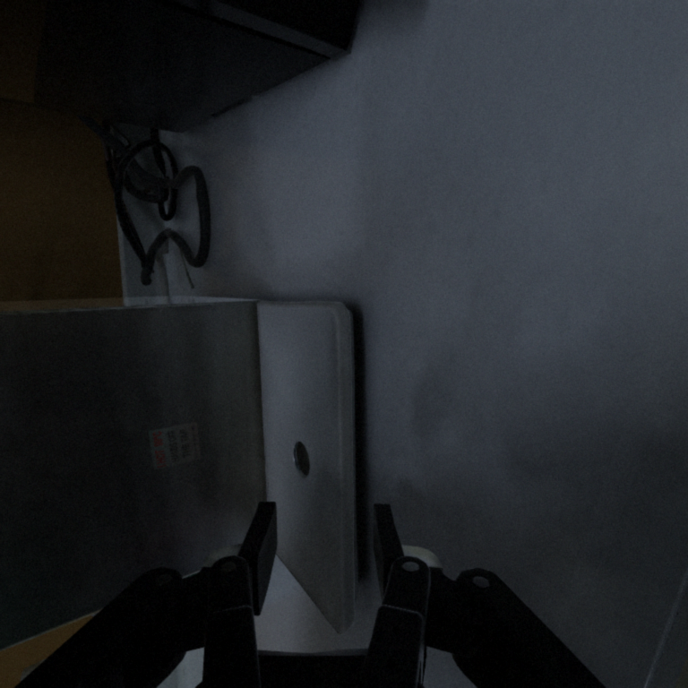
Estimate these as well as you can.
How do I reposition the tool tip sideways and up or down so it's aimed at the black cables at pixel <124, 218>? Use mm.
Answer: 205 millimetres to the left; 160 millimetres up
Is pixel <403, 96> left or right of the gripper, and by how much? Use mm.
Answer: 33 millimetres to the right
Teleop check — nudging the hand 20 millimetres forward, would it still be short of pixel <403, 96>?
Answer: yes
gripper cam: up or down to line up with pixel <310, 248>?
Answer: up
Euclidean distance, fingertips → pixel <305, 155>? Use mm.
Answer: 202 millimetres
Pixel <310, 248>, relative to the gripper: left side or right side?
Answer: left
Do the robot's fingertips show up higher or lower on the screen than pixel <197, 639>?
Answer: higher
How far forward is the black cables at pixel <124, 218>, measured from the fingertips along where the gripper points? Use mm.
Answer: 257 millimetres
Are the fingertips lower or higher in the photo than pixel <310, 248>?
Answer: lower
